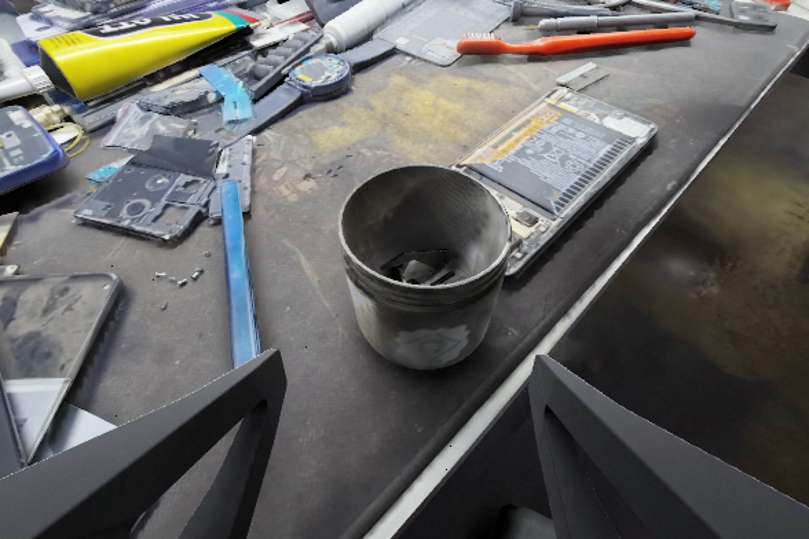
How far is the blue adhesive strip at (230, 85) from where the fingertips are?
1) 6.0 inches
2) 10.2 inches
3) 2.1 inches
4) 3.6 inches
2
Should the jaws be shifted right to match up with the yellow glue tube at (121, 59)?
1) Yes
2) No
2
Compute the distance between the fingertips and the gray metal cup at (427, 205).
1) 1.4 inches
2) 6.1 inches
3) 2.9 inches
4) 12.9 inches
3
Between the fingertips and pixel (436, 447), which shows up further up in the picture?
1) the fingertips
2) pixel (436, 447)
1
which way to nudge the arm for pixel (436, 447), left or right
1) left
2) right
2
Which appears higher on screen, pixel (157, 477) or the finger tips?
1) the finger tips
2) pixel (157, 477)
1
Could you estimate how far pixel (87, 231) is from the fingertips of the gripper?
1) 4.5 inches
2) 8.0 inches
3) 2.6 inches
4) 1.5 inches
2
